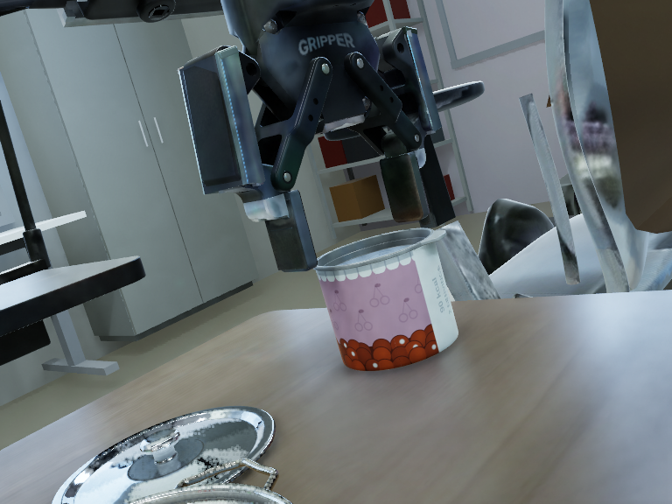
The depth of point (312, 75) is 309 mm.
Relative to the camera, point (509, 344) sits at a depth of 319 mm.
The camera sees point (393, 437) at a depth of 259 mm.
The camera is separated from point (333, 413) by 297 mm.
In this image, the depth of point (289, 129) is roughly 302 mm.
